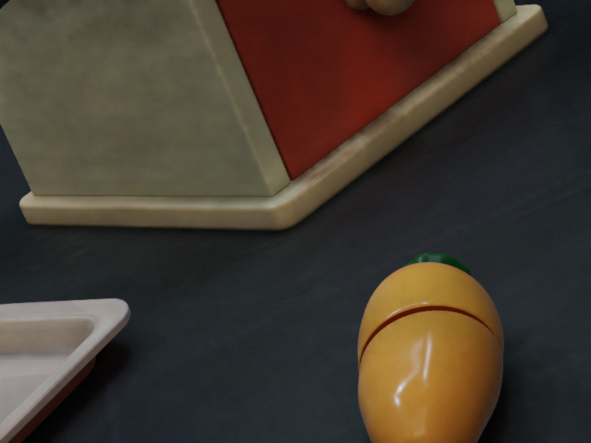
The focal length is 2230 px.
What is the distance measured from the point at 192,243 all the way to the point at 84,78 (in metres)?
0.071

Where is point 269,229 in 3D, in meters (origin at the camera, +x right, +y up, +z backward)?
(-0.008, -0.003, -0.731)

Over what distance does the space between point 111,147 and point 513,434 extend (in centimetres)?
27.4

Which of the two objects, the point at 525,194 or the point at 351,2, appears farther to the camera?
the point at 351,2

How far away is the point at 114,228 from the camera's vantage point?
0.794 m

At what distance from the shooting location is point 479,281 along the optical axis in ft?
2.078

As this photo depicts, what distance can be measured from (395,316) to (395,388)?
0.026m

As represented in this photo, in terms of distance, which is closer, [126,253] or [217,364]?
[217,364]

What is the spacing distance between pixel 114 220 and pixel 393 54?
11.6 cm

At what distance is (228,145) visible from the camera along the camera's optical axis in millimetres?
733

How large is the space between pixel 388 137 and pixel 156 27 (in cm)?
8.9

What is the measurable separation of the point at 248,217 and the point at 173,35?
0.065 m

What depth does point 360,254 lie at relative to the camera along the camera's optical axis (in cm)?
68.4

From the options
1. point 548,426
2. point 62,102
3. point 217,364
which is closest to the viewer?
point 548,426

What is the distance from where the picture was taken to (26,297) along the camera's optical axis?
0.764 metres

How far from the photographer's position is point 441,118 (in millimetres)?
768

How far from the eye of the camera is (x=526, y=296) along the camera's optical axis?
612 mm

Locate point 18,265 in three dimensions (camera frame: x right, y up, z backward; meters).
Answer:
(-0.099, -0.016, -0.797)

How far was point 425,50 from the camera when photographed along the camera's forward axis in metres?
0.778

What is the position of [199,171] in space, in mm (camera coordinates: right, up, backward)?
(-32, 17, -751)

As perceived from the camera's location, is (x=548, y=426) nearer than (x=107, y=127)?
Yes

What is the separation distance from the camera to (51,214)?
0.817m

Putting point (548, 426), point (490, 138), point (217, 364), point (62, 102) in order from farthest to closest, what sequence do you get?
point (62, 102) > point (490, 138) > point (217, 364) > point (548, 426)
